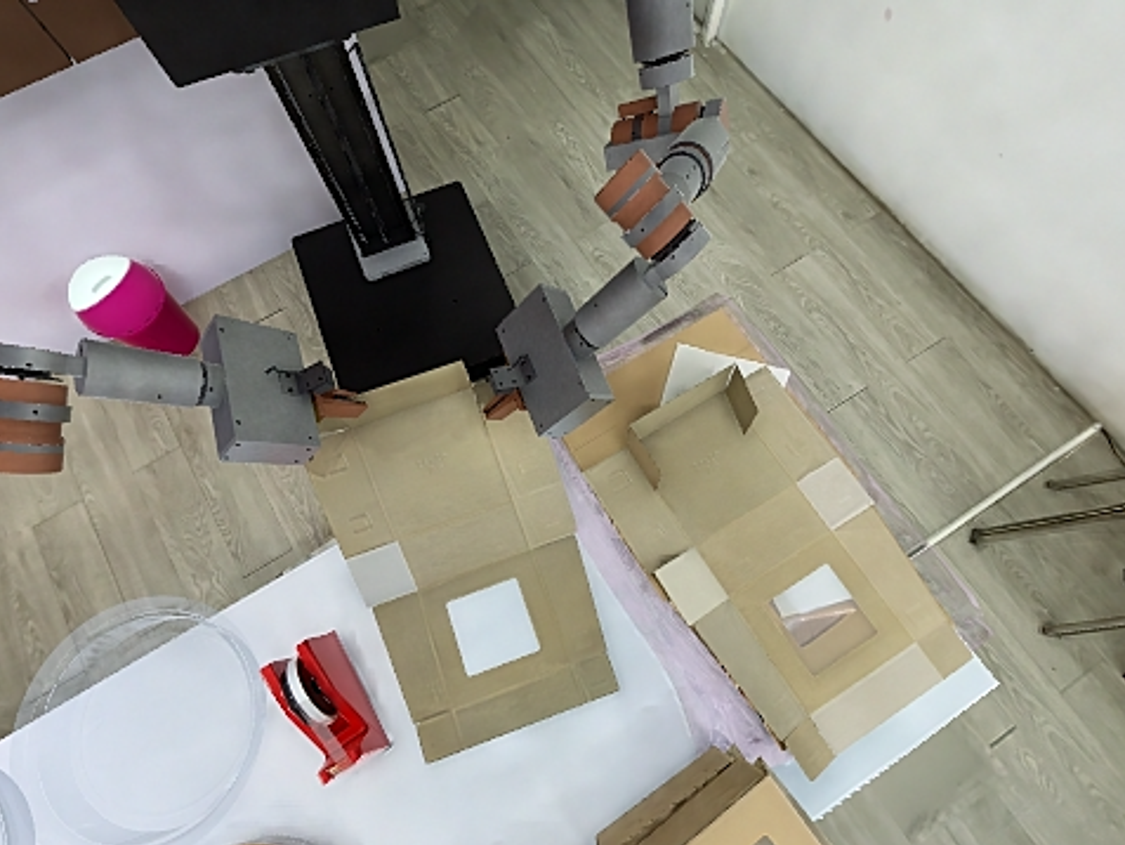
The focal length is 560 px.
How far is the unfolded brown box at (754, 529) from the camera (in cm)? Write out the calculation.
True size ≈ 46.4 cm
Opposite edges: (659, 406), (895, 712)
Size in pixels = √((895 − 659)² + (712 − 406)²) = 386 px
Distance = focal length × true size / size in pixels = 560 × 46.4 / 386 = 67.3 cm
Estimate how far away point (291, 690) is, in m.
0.63
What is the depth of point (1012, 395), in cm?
169.1
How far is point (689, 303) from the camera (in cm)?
180.5
